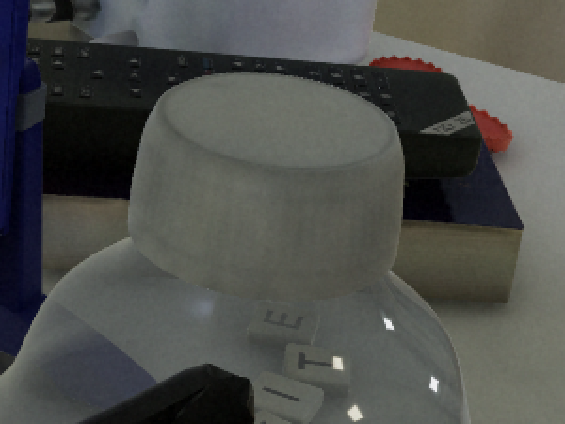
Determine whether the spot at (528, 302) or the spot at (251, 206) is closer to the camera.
The spot at (251, 206)
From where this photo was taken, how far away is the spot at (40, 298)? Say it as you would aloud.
Nineteen inches
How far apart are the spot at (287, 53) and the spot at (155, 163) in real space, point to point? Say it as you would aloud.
Twenty inches
